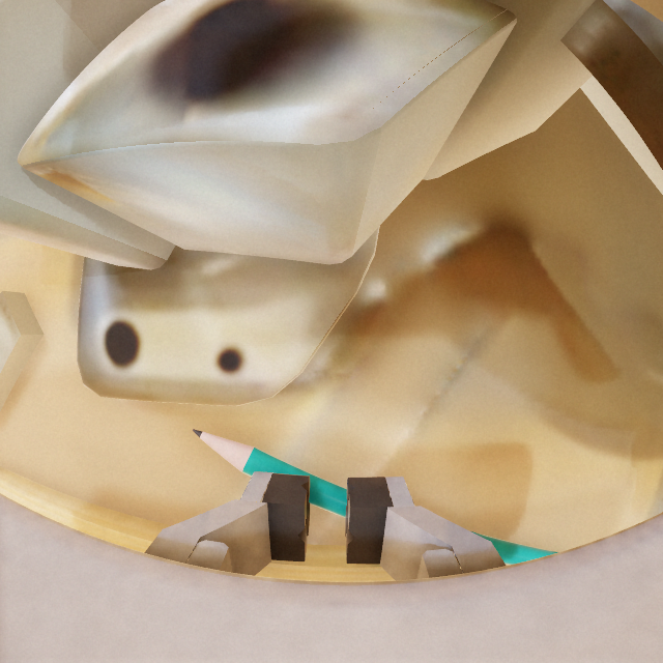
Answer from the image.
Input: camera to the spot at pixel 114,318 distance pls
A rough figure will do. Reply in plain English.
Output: About 0.07m.
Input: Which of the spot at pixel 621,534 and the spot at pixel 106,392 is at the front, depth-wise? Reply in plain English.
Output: Closer: the spot at pixel 621,534
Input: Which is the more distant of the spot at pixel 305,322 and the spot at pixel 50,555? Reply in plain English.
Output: I'd go with the spot at pixel 305,322.
